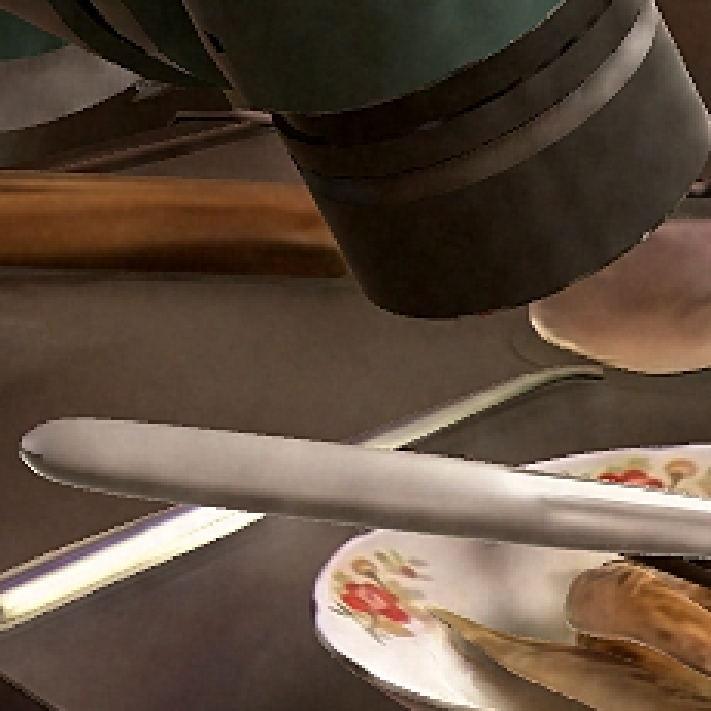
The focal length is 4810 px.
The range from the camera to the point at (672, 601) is 1.33 metres.
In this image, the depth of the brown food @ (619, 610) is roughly 1.34 metres.
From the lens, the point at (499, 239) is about 0.88 metres away.
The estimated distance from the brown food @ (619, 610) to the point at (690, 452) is 0.11 metres.
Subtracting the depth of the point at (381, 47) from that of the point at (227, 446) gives 0.30 metres.
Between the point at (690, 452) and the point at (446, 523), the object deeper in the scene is the point at (690, 452).
